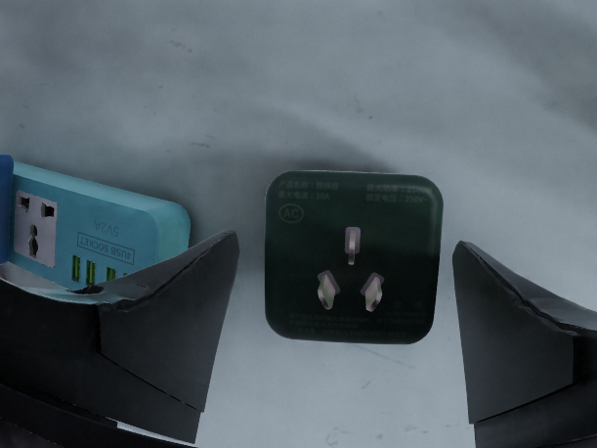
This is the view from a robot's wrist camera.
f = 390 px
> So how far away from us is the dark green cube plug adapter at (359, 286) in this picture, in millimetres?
Roughly 121 mm.
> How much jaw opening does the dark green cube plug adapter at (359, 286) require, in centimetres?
It measures about 6 cm.
